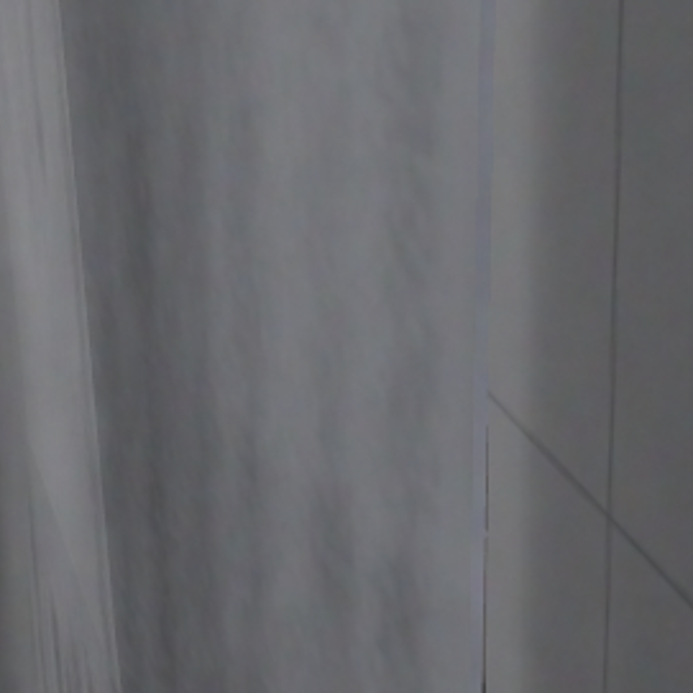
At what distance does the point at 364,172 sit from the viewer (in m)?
0.069

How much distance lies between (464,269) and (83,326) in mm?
42

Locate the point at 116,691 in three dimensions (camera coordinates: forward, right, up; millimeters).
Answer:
(112, -14, -21)

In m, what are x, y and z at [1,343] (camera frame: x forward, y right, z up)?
(0.152, -0.028, 0.000)

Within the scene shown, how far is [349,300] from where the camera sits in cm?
7.2

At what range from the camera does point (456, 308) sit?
0.065 meters

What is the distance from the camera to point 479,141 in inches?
2.47

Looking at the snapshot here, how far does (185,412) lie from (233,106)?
0.018 m

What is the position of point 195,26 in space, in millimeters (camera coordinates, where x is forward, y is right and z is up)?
(79, -6, 13)

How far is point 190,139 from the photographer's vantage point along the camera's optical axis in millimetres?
82

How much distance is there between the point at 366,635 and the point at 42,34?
1.61 inches

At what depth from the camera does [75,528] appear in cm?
12.0

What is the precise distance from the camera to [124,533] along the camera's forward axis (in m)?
0.102

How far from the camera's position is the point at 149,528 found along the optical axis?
0.323 ft

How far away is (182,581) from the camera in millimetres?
96
